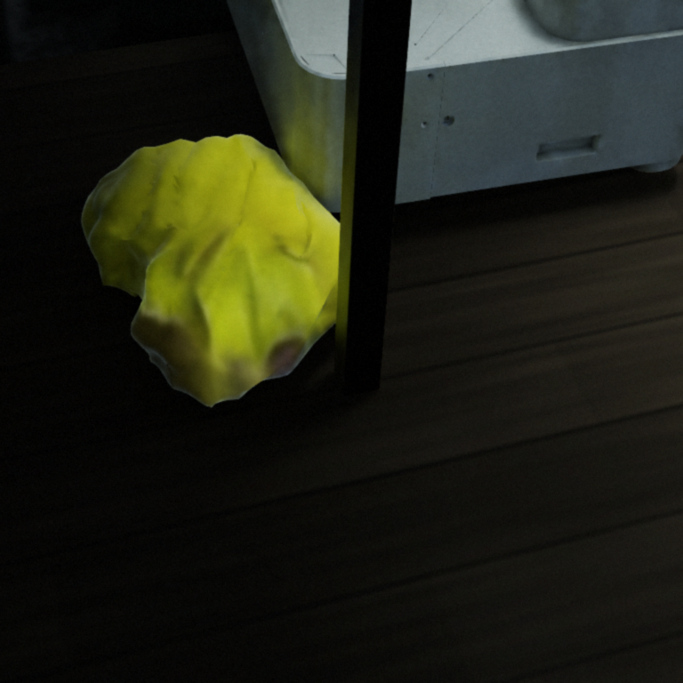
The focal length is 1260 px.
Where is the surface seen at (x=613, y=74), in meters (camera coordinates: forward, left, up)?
(1.392, -0.301, 0.296)

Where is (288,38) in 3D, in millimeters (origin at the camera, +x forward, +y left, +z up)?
(1345, 57, 324)

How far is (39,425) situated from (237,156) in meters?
0.365

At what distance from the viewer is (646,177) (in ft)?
5.194

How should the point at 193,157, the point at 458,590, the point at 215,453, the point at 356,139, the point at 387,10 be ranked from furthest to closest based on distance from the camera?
the point at 193,157
the point at 215,453
the point at 458,590
the point at 356,139
the point at 387,10

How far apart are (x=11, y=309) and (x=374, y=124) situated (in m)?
0.538

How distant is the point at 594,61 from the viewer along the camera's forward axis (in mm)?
1372

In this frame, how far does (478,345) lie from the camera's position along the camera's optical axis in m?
1.384

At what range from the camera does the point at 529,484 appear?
1261mm

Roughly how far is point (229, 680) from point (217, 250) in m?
0.426

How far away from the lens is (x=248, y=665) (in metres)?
1.119

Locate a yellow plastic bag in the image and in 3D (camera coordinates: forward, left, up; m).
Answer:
(161, 238), at (1.298, 0.186, 0.106)

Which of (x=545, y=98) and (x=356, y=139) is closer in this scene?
(x=356, y=139)

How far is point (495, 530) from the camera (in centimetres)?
122.2

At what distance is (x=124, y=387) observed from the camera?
52.29 inches

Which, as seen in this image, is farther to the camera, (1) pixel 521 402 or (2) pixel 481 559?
(1) pixel 521 402

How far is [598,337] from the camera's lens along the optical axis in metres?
1.397

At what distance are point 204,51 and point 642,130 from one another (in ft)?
2.039
